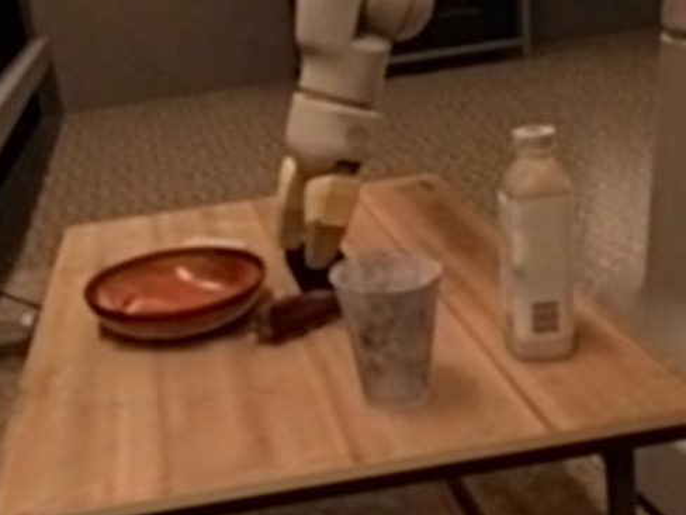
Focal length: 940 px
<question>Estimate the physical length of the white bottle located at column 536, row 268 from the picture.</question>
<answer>19.1 cm</answer>
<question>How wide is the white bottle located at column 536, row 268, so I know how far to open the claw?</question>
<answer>6.3 cm</answer>
